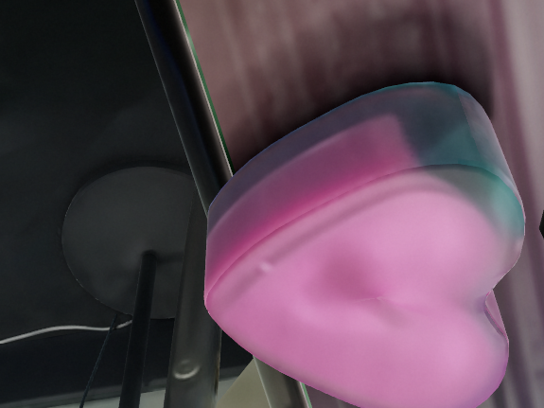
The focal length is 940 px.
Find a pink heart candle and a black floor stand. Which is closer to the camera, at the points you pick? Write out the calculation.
Pink heart candle: at (435, 211), depth: about 12.3 cm
Black floor stand: at (109, 221), depth: about 145.5 cm
Comparison: 12.3 < 145.5
Closer: pink heart candle
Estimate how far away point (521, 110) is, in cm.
14.3
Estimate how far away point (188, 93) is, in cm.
16.2
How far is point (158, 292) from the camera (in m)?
1.52
